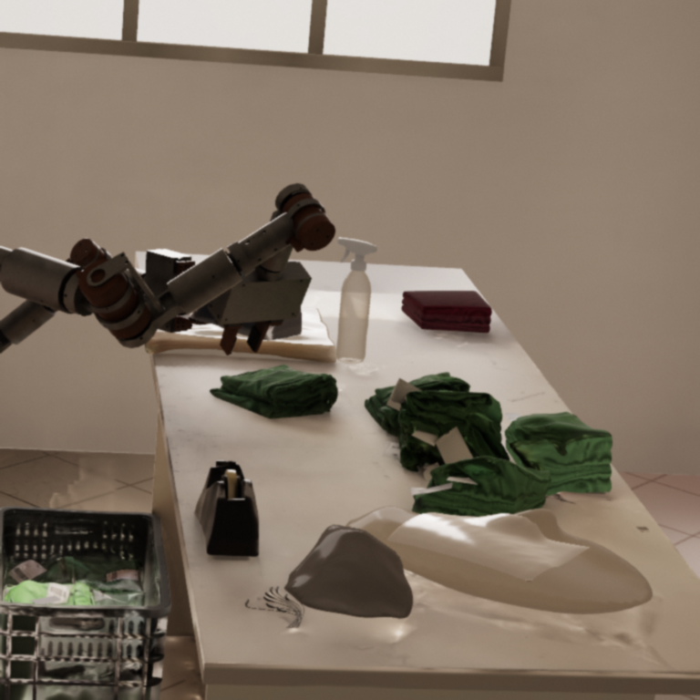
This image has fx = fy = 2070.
Could you check which is nearer to the camera, the spray bottle at pixel (x=355, y=285) or the folded green garment at pixel (x=547, y=432)? Answer: The folded green garment
Could you figure out which of the plastic bag at pixel (x=520, y=540) and the spot at (x=319, y=405) is farther away? Answer: The spot at (x=319, y=405)
So is the spot at (x=153, y=668) further from the camera than 3 m, would you say? Answer: Yes
Is the spot at (x=10, y=334) less than 1.8 m out from the lens? Answer: No
